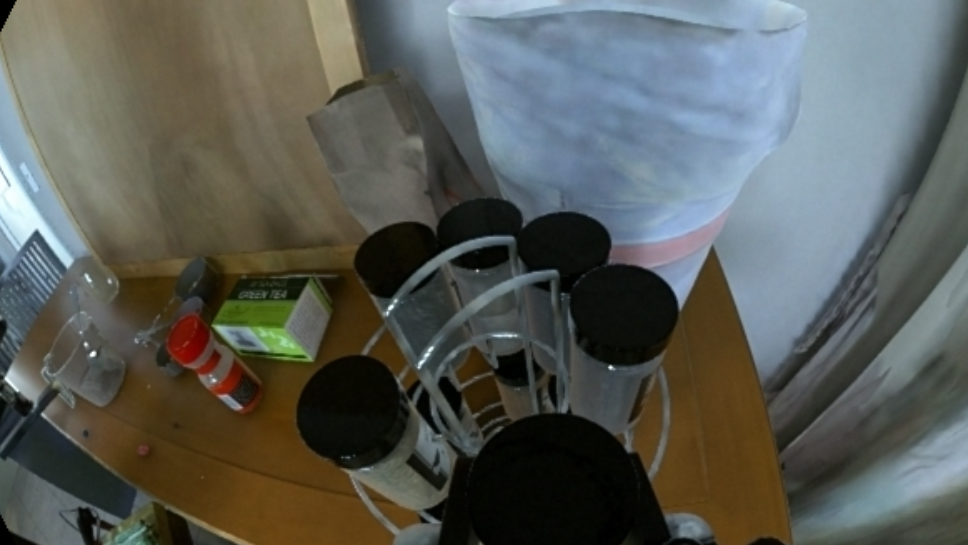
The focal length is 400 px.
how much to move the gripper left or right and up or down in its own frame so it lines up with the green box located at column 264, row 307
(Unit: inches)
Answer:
In the gripper's frame, pointing the fingers straight at the green box located at column 264, row 307 calls for a shift of 12.4 inches to the left and 1.7 inches down.
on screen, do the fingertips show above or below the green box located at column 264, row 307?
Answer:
In the picture, the fingertips are below the green box located at column 264, row 307.
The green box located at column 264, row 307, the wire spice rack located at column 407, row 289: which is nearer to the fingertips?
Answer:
Nearer: the wire spice rack
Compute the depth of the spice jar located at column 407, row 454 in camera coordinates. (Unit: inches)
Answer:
I'd say 5.5 inches.
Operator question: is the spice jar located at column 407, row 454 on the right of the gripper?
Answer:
no
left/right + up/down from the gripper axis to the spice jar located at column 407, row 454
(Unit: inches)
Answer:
Move the gripper 2.1 inches to the left and 0.5 inches down.
